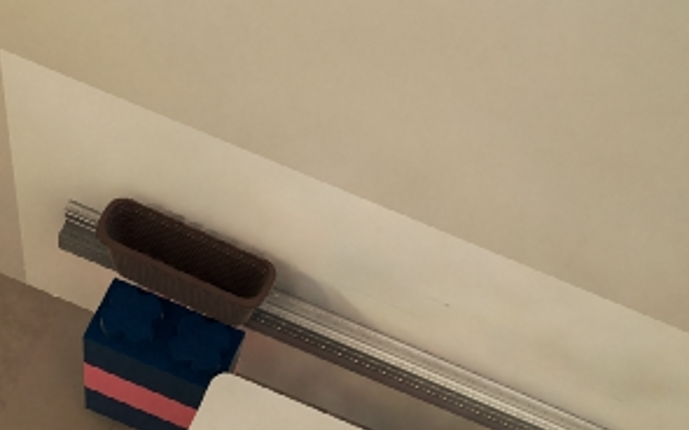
(1) Is the spot at pixel x=421, y=99 nearer to the camera than the basket at pixel x=220, y=283, or the other way round?
Solution: spot at pixel x=421, y=99
(2) Could you work out the distance between the basket at pixel x=220, y=283 and the spot at pixel x=82, y=403 in m?
Solution: 0.57
(3) Of the two, the spot at pixel x=206, y=96 and the spot at pixel x=73, y=281, which one is farther back?
Solution: spot at pixel x=73, y=281
(4) Let me know the depth of the spot at pixel x=82, y=403. Measure in m.
Solution: 3.09
(5) Could you estimate how far the spot at pixel x=73, y=19 is from the camera in m?
Solution: 2.20
(6) So how far away from us is the spot at pixel x=302, y=146 in this picture in m?
Solution: 2.26
(7) distance camera the spot at pixel x=683, y=281
Measure in m.
Solution: 2.18
